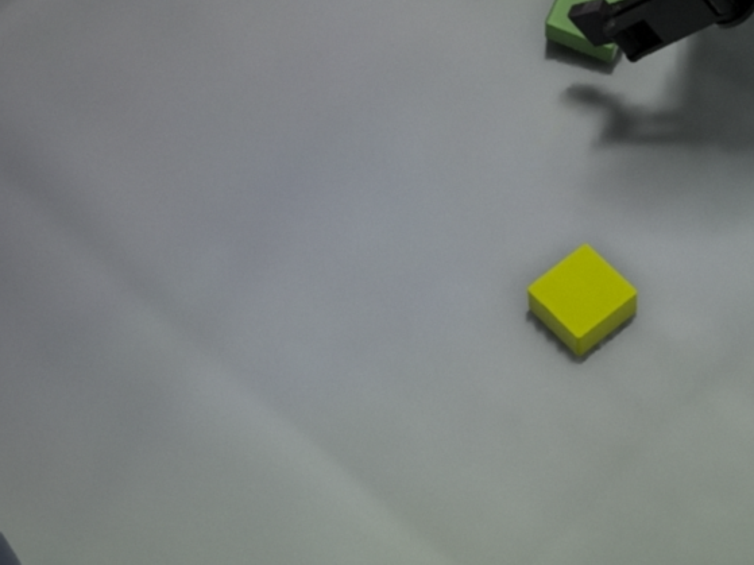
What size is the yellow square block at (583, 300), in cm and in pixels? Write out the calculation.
Real span ≈ 3.3 cm
Opposite edges: (551, 268), (613, 330)
Span in the image = √((613 - 551)² + (330 - 268)²) = 88 px
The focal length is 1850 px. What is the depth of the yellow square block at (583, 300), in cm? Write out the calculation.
Distance = focal length × real span / span in the image = 1850 × 3.3 / 88 = 69.4 cm
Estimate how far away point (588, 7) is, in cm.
72.6
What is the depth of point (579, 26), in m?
0.734
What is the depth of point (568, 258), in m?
0.707
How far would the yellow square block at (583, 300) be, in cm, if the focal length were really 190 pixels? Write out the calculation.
Distance = focal length × real span / span in the image = 190 × 3.3 / 88 = 7.1 cm
